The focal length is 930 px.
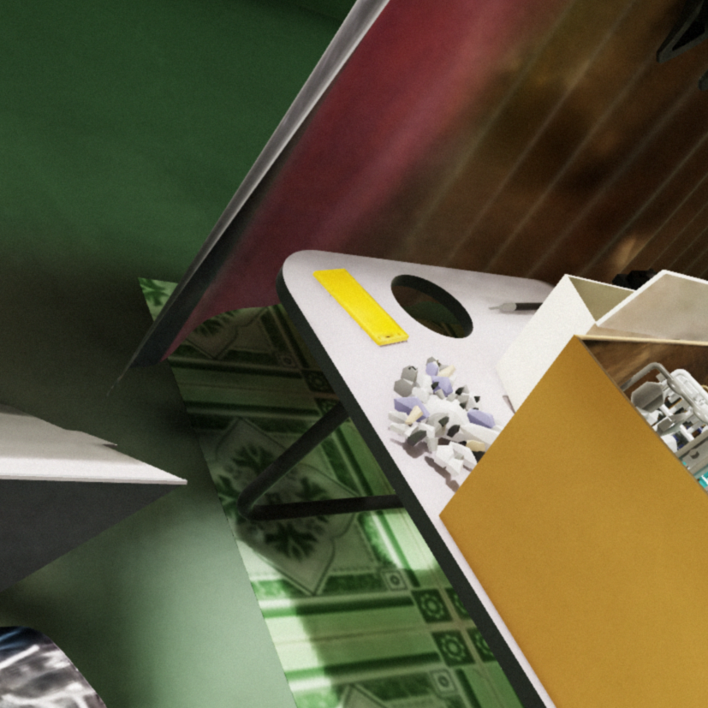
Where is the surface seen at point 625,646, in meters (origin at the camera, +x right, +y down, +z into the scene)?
(0.140, 0.151, 0.487)

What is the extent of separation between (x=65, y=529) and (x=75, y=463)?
0.124 feet

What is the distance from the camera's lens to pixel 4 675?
50.4 centimetres

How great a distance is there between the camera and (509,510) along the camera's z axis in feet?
1.819

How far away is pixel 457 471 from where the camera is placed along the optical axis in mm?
624

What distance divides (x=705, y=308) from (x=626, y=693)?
0.340 meters

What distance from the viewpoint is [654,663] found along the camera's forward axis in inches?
18.63

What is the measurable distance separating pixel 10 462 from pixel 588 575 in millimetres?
318

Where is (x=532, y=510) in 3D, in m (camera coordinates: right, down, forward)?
(0.103, 0.090, 0.540)

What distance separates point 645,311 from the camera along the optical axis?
0.696 meters

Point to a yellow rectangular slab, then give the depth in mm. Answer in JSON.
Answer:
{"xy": [334, 281], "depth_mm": 763}

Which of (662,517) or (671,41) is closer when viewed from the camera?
(662,517)

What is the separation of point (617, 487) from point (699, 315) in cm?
28.6

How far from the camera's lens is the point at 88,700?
1.658ft

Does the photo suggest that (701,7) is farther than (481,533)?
Yes

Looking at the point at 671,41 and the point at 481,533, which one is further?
the point at 671,41

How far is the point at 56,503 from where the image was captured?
19.53 inches

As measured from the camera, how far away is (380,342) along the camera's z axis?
725 millimetres
